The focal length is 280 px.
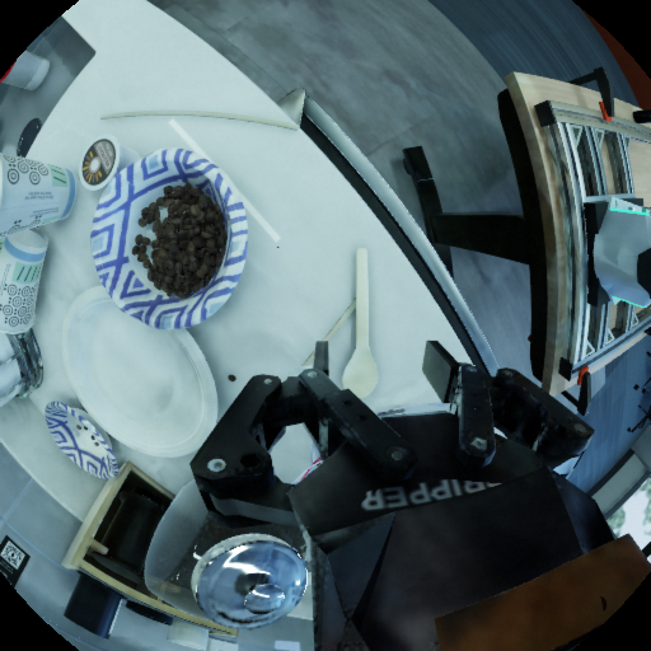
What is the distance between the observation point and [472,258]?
1095 millimetres

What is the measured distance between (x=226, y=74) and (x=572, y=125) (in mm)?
483

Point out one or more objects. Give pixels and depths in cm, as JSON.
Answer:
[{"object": "patterned bowl", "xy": [73, 448], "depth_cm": 29.9}, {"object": "spoon", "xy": [364, 371], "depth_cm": 27.9}]

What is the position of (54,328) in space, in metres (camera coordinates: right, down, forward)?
(-0.362, 0.004, 0.250)

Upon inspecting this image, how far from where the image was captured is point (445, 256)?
36.98 inches

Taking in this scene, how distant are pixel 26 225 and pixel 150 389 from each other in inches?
9.11

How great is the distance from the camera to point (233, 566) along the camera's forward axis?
18.9cm

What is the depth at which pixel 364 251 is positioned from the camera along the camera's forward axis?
23.5 centimetres

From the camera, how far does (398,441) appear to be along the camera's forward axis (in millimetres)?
72

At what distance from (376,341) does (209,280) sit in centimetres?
16.5

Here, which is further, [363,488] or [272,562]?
[272,562]

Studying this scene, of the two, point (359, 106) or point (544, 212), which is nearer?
point (544, 212)

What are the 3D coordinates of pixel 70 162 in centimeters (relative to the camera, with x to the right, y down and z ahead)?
(-28.6, -18.3, 18.3)

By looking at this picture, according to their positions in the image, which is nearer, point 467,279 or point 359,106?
point 359,106

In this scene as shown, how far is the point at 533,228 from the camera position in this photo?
1.272ft

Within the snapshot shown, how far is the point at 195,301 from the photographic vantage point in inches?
8.59

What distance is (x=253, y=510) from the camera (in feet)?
0.217

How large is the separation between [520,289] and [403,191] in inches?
29.93
